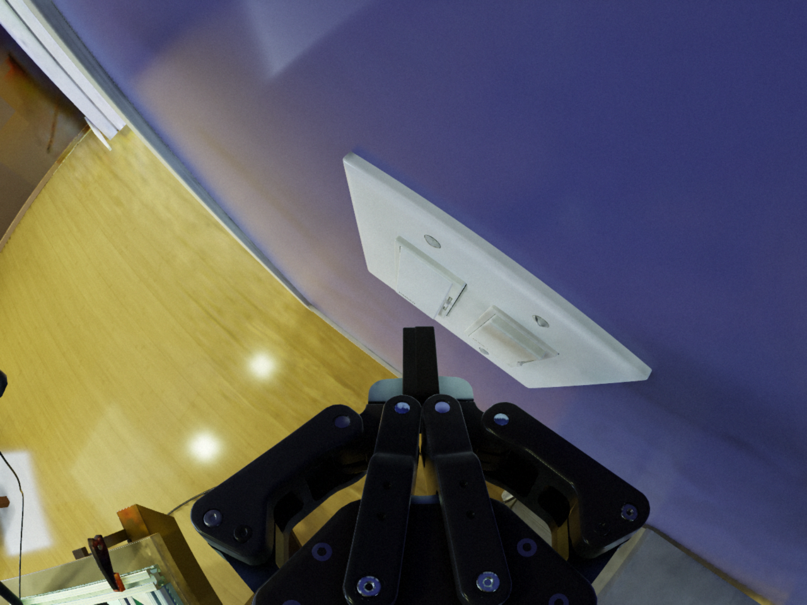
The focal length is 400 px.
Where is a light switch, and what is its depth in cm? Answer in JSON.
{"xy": [425, 299], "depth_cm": 19.1}
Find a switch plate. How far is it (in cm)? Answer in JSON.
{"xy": [500, 279], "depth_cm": 12.6}
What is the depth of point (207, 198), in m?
0.56
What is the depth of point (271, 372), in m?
1.33
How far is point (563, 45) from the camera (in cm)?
4.8
